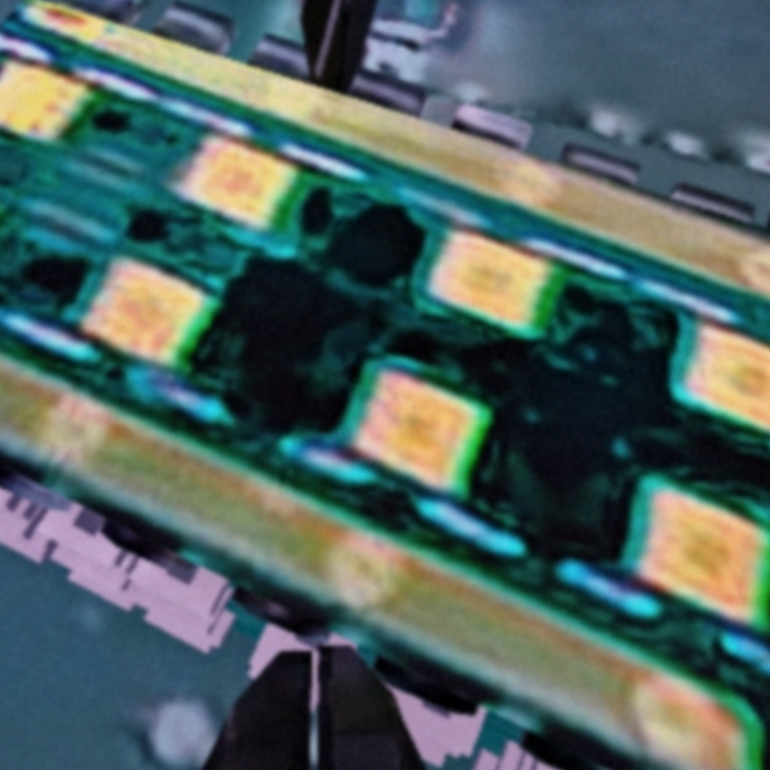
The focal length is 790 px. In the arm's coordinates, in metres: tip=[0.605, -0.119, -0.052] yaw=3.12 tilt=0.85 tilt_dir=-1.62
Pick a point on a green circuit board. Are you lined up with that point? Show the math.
Green circuit board: pixel (144, 244)
Going straight down, the gripper lands at: (322, 669)
Gap right in the picture ~ -0.031 m
Gap up in the picture ~ 0.065 m
Picture right, in the arm's axes = (cos(yaw), sin(yaw)) = (cos(3.12), sin(3.12)) = (-1.000, 0.022)
Picture up, in the arm's axes = (-sin(yaw), cos(yaw)) = (-0.022, -1.000)
Move = gap right * picture right + gap up * picture up = -0.031 * (-1.000, 0.022) + 0.065 * (-0.022, -1.000) = (0.030, -0.066) m
Target = tip + move = (0.605, -0.119) + (0.030, -0.066) = (0.635, -0.185) m
Distance to move = sqrt(0.030**2 + (-0.066)**2) = 0.072 m
Lined up (within 0.02 m)? 0.072 >= 0.02, so no
